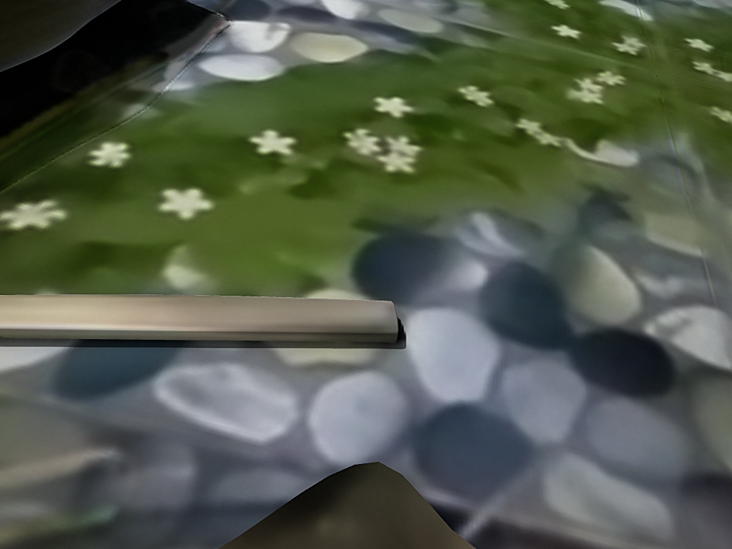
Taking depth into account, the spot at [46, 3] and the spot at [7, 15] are 0.9 inches apart.
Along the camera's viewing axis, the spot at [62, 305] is 10.7 inches out.
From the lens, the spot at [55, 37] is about 15.2 inches away.
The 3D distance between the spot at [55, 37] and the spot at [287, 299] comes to 8.0 inches.
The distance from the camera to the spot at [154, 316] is 10.9 inches.
